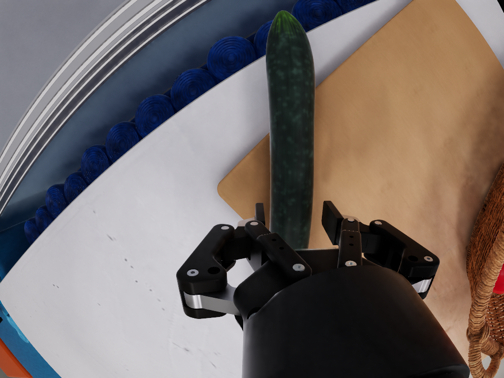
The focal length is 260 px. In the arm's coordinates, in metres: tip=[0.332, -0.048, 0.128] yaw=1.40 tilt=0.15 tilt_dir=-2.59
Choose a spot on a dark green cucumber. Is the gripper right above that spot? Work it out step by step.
Dark green cucumber: at (294, 47)
Going straight down, the gripper lands at: (290, 201)
Error right in the picture ≈ -0.001 m
Error up in the picture ≈ 0.133 m
Picture right, in the arm's axes = (cos(yaw), sin(yaw)) = (cos(1.40), sin(1.40)) = (0.170, 0.985)
Picture up, in the arm's axes = (-sin(yaw), cos(yaw)) = (-0.985, 0.170)
Move = error right · picture right + error up · picture up = -0.001 · (0.170, 0.985) + 0.133 · (-0.985, 0.170) = (-0.131, 0.022) m
Target = tip + move = (0.332, -0.048) + (-0.131, 0.022) = (0.201, -0.026) m
Length of the move = √((-0.131)² + 0.022²) = 0.133 m
Lined up (within 0.02 m)? 0.133 ≥ 0.02, so no
